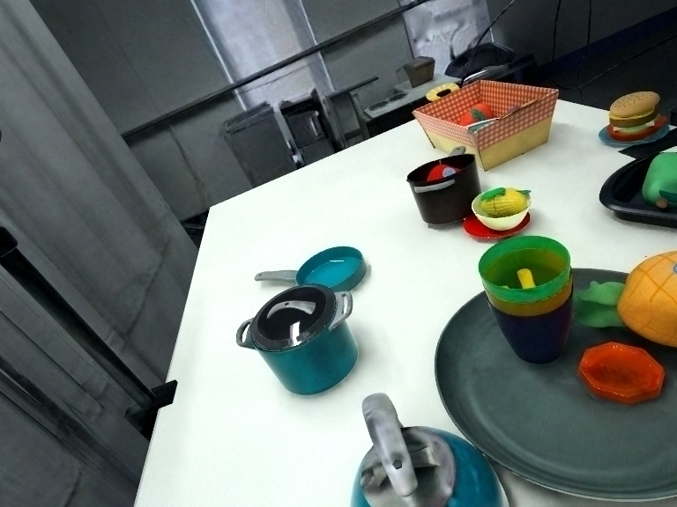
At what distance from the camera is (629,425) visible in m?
0.344

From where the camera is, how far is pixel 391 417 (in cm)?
28.8

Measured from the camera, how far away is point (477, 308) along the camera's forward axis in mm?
483

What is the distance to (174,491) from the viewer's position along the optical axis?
1.508 ft

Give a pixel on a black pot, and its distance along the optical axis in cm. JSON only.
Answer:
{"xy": [465, 183], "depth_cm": 64.6}

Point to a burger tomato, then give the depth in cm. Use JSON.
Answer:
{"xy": [617, 135], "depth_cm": 70.3}

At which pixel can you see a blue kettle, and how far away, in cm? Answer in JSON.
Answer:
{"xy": [381, 429], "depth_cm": 28.1}

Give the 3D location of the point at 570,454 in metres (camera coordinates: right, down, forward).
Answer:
(0.191, 0.165, 0.342)

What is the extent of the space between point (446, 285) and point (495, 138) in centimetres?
34.4

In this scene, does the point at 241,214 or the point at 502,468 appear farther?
the point at 241,214

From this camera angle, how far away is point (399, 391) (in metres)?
0.460

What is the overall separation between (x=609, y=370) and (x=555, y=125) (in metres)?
0.640

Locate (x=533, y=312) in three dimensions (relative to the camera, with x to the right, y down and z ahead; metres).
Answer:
(0.170, 0.052, 0.363)

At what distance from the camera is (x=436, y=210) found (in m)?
0.666

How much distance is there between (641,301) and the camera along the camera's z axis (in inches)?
13.47

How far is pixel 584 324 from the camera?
0.390 m

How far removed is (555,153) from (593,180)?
132mm

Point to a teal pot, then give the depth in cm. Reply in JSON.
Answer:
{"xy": [328, 352], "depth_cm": 47.2}

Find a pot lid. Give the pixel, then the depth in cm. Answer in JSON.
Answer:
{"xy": [294, 327], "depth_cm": 47.1}

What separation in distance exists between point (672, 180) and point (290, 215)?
70.0 cm

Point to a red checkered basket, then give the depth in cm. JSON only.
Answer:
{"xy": [529, 128], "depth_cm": 77.5}

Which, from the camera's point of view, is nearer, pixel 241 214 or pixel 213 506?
pixel 213 506

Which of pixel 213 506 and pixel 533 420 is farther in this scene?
pixel 213 506
